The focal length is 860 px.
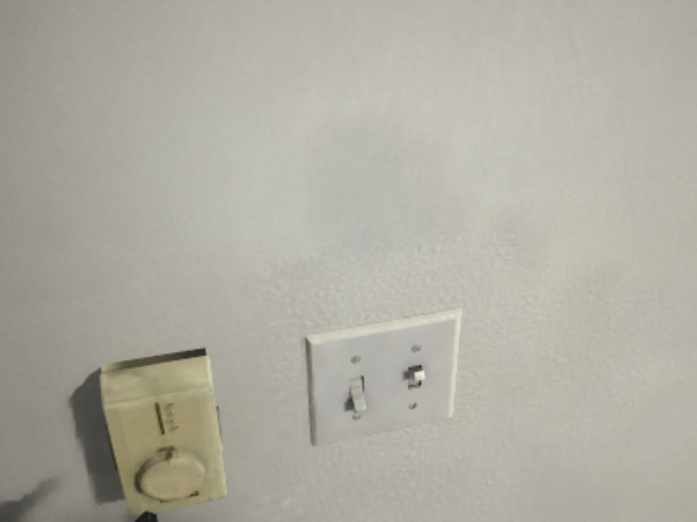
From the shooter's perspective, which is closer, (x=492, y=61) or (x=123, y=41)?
(x=123, y=41)

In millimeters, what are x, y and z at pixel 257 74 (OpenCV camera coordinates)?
(-51, -105, 483)

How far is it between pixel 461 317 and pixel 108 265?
255 millimetres

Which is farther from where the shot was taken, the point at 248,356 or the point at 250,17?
the point at 248,356

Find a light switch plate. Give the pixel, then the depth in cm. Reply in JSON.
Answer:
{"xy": [394, 351], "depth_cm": 63.1}

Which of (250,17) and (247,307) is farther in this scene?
(247,307)

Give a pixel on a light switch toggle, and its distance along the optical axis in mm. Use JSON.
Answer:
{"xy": [355, 382], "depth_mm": 640}

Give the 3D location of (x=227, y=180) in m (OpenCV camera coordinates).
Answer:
(-0.072, -0.048, 0.518)

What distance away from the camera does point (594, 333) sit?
2.237ft

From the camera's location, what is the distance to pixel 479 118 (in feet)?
1.76

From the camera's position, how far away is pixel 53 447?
0.61 meters

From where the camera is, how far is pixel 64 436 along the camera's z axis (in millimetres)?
605

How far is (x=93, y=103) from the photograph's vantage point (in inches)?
18.50

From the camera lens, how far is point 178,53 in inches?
18.31

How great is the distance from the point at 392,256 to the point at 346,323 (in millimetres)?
62

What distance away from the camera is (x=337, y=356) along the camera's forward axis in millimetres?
619

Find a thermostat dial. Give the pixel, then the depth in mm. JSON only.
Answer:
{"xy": [188, 477], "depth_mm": 591}

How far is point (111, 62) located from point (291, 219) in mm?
148

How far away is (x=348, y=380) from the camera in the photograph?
0.64 meters

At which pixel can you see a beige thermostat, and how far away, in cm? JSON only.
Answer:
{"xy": [180, 418], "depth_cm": 56.6}

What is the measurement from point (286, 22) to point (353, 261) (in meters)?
0.17
